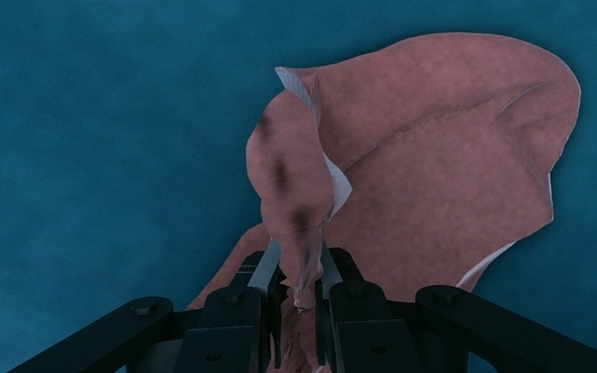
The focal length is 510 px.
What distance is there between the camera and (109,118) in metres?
0.17

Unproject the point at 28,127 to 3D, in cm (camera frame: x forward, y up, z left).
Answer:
(17.5, 2.0, 9.2)

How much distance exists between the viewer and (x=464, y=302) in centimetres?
10.7

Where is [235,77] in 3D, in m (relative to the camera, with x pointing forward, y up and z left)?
(0.171, 0.037, 0.021)

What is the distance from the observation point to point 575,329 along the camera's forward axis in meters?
0.20

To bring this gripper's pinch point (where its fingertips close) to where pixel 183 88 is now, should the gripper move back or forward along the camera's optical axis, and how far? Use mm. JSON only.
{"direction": "forward", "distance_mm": 20}

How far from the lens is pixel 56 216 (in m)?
0.18

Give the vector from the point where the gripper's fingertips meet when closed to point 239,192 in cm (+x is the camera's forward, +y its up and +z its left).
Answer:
(2.9, 2.4, 2.1)

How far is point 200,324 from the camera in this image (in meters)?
0.10

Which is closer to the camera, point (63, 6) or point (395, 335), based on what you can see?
point (395, 335)

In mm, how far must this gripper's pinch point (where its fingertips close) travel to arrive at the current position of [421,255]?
44

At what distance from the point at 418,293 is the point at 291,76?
0.06m

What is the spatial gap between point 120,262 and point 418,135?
0.379 feet

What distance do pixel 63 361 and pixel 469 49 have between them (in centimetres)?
13.7

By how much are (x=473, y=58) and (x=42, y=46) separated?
0.454ft

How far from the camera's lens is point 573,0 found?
167mm

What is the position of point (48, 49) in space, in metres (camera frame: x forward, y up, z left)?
(0.168, 0.045, 0.082)

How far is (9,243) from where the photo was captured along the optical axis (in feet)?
0.61

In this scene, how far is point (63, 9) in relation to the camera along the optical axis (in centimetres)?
16.5

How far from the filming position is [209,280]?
0.627 feet

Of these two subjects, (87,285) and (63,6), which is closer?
(63,6)

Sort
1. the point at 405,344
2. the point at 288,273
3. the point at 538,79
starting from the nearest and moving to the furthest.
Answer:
the point at 405,344, the point at 288,273, the point at 538,79

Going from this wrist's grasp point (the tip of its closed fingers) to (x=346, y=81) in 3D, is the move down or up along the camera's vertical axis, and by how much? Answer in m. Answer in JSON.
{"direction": "up", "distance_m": 0.057}

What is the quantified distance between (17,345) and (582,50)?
0.23 meters

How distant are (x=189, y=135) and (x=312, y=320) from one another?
8.2 centimetres

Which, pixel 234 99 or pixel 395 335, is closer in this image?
pixel 395 335

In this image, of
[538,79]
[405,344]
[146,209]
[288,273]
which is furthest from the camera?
[146,209]
